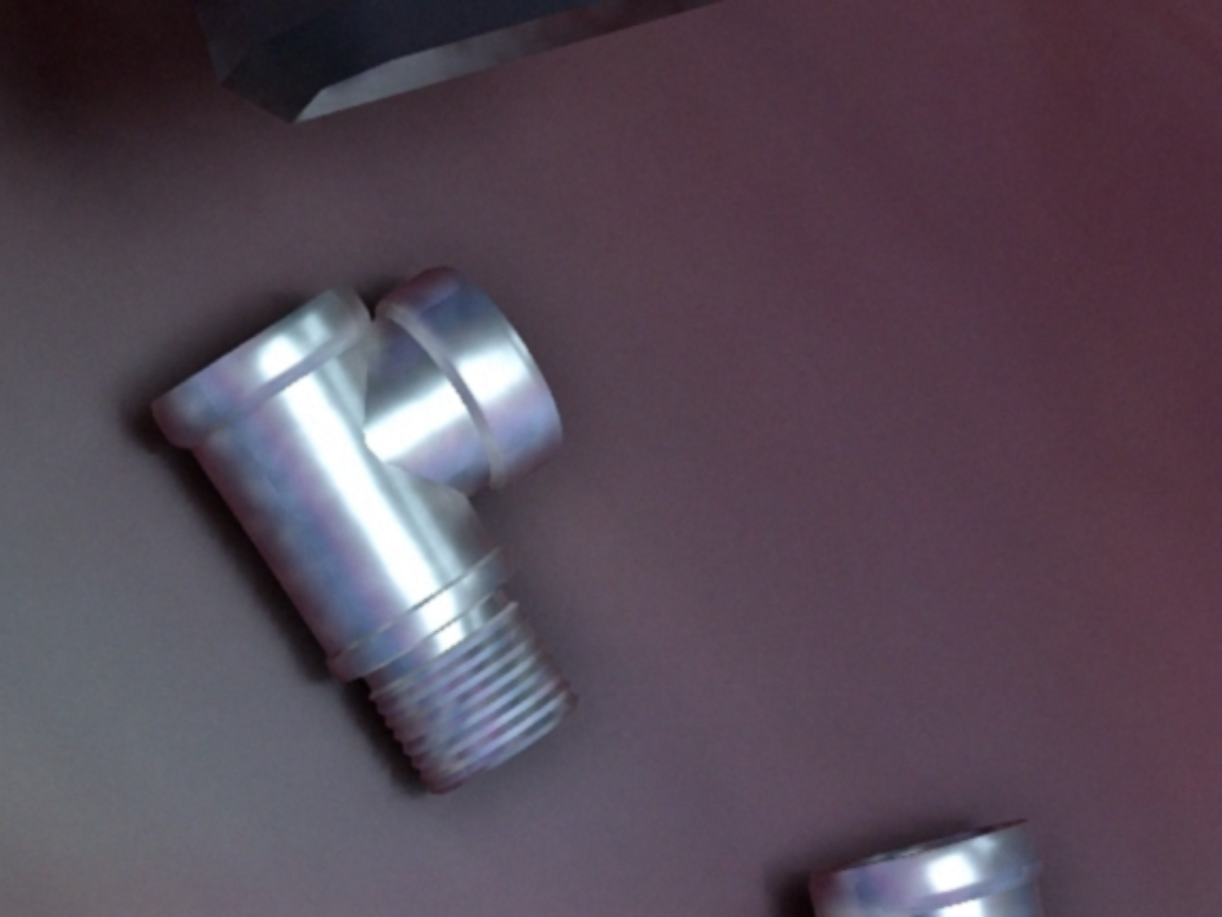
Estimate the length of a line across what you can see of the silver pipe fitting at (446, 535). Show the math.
Physical span ≈ 5.3 cm
Edge pixels: (290, 313), (572, 712)
Span in the image = sqrt((572 - 290)^2 + (712 - 313)^2) = 489 px
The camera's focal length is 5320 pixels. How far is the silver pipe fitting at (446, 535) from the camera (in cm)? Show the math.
Depth = focal length * physical span / span in the image = 5320 * 5.3 / 489 = 57.7 cm
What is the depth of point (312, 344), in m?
0.570
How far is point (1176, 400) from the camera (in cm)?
61.7
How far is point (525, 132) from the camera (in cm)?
60.6
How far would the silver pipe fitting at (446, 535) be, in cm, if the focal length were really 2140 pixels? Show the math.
Depth = focal length * physical span / span in the image = 2140 * 5.3 / 489 = 23.2 cm
